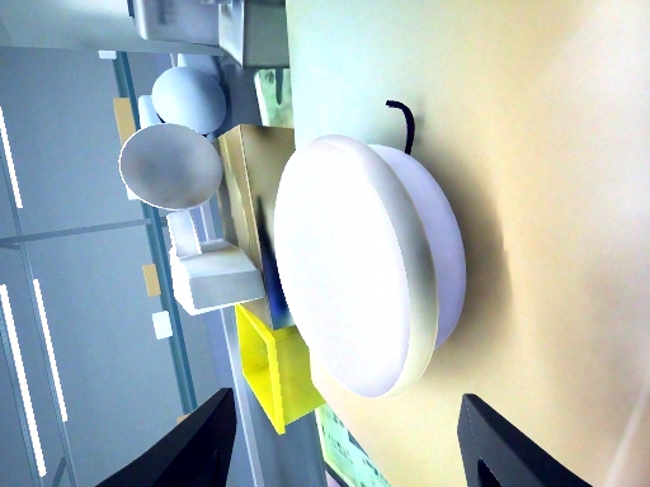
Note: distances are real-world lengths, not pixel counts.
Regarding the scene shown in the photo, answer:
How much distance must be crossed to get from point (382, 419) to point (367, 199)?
153mm

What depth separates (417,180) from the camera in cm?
14.6

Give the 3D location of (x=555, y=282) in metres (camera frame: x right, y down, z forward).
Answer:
(0.071, 0.012, 0.119)

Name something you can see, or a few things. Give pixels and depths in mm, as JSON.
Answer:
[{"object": "round white fixture", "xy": [339, 280], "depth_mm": 156}]

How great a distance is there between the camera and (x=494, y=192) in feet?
0.434

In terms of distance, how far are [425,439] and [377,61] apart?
7.21 inches

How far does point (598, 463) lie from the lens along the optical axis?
117 mm

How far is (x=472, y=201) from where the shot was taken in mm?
141

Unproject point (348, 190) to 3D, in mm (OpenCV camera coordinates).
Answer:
(8, -19, 138)

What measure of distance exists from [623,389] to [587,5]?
0.104m

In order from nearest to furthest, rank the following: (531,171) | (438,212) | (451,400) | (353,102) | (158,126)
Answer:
(531,171), (438,212), (451,400), (353,102), (158,126)

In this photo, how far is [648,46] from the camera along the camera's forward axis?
0.293 ft

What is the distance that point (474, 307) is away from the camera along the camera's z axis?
150 millimetres

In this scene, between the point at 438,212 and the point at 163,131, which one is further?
the point at 163,131

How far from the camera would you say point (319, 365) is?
296 millimetres

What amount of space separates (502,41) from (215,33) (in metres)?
0.306

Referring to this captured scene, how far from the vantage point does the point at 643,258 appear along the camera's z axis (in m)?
0.098

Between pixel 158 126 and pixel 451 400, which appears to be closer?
pixel 451 400
